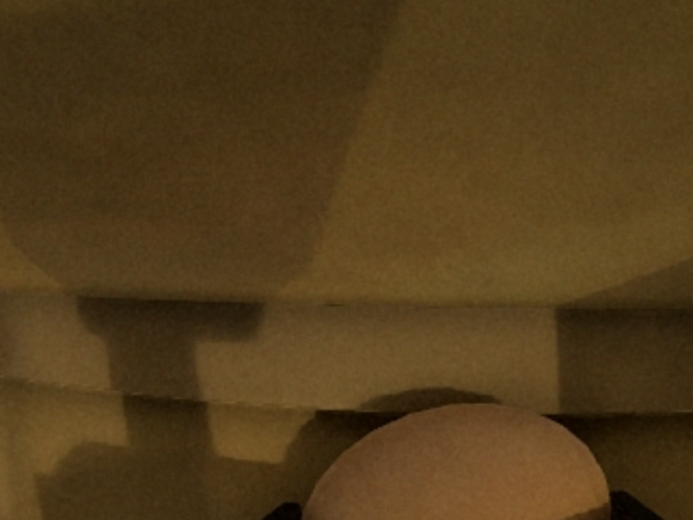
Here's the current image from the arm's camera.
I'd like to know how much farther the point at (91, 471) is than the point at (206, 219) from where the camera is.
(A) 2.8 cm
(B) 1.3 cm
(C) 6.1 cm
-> (C) 6.1 cm
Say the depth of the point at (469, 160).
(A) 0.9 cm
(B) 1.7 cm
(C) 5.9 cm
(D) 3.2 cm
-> (C) 5.9 cm
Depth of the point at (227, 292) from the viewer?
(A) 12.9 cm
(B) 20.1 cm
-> (A) 12.9 cm
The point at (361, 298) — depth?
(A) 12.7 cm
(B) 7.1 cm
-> (A) 12.7 cm
